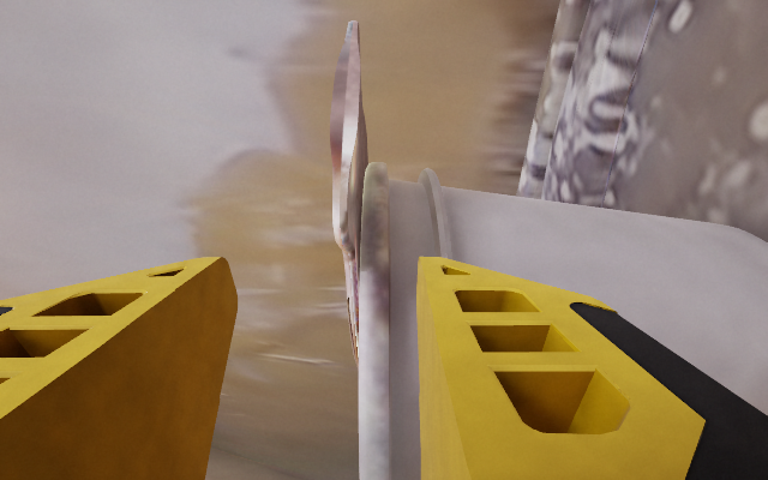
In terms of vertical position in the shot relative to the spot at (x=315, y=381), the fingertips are further up.
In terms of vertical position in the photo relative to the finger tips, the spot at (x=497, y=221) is further up.
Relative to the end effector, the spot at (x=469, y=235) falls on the right.
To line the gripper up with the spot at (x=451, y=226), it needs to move 4.1 cm right.
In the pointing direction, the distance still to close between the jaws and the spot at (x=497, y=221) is 7.4 cm.
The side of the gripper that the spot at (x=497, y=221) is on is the right.
